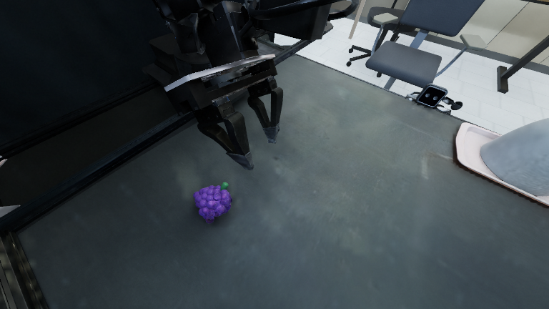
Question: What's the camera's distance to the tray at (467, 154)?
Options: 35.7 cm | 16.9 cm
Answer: 35.7 cm

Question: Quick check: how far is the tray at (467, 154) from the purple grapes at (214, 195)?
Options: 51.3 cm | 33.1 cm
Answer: 51.3 cm

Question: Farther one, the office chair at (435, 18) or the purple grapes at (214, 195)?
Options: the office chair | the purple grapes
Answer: the office chair

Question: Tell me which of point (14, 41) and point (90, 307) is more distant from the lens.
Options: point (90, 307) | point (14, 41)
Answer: point (14, 41)

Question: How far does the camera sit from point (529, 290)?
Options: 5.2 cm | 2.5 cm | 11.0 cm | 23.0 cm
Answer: 23.0 cm

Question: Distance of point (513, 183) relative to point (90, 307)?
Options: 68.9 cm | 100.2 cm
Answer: 68.9 cm

